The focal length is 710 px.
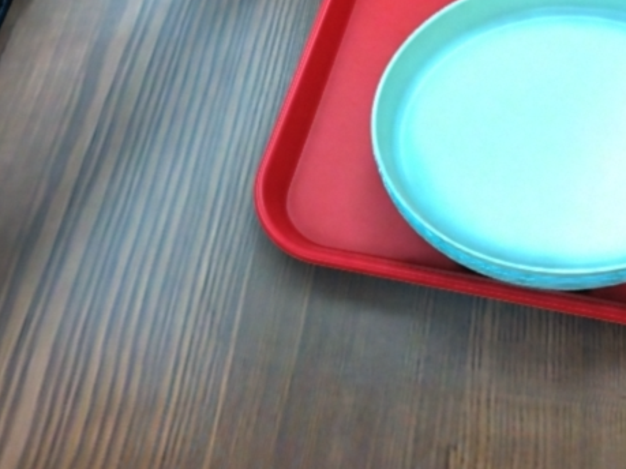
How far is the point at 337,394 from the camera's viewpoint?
0.346 meters

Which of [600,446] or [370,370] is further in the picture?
[370,370]

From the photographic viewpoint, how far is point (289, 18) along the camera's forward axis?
47.0 centimetres

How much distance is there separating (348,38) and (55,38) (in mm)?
220

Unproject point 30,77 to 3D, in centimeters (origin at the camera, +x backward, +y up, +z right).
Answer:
(-50.1, 11.1, -19.9)

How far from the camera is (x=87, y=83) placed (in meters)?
0.484

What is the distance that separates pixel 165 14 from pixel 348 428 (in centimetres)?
31.8

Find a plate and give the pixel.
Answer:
(602,179)

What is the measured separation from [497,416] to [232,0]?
325 millimetres

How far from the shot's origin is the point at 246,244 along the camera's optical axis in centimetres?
39.7

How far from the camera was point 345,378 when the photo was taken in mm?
349

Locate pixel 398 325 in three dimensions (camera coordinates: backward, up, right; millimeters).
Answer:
(-355, -45, 43)

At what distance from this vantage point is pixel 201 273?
395 millimetres

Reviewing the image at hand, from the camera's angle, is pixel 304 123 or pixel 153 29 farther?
pixel 153 29

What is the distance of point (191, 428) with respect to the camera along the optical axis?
13.99 inches

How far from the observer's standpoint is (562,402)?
0.321 meters

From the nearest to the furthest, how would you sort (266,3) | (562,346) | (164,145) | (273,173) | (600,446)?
(600,446), (562,346), (273,173), (164,145), (266,3)

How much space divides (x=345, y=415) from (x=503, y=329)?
0.086 meters
